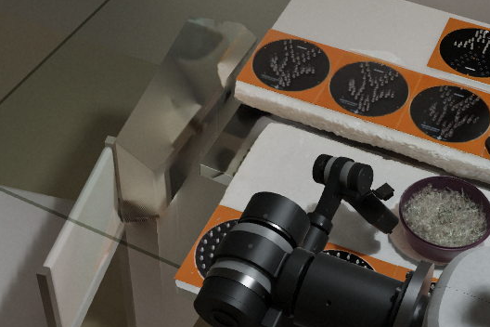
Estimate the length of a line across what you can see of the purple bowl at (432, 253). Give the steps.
Physical size ≈ 19.1 cm
Edge pixels: (405, 237), (483, 193)
Size in pixels = √((483 - 405)² + (237 - 193)²) = 90 px
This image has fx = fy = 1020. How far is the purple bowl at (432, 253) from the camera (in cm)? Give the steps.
Depth = focal length · physical size / size in pixels = 1020 · 19.1 / 90 = 216.5 cm
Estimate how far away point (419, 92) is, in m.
2.41
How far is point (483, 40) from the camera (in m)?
2.54
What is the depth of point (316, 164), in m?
1.88
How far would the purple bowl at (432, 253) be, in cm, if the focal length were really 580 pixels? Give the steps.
Depth = focal length · physical size / size in pixels = 580 · 19.1 / 90 = 123.1 cm
